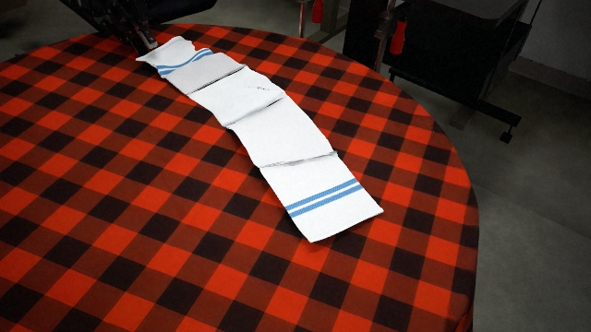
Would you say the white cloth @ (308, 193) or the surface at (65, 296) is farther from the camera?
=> the white cloth @ (308, 193)
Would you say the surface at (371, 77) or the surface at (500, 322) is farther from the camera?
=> the surface at (500, 322)
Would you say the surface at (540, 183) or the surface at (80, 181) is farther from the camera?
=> the surface at (540, 183)
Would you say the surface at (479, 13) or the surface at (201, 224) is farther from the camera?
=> the surface at (479, 13)
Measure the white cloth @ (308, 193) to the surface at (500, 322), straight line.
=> 103.3 cm
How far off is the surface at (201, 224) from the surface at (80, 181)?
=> 19.8 cm
